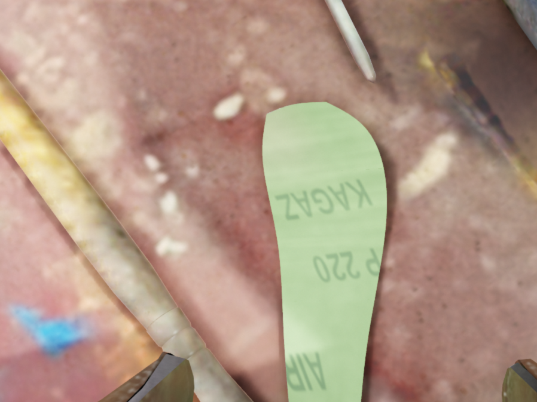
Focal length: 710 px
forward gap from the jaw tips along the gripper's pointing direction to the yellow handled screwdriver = 9.6 centimetres
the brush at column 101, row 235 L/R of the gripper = Left
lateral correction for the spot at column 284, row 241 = Left
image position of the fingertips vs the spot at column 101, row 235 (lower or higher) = Lower
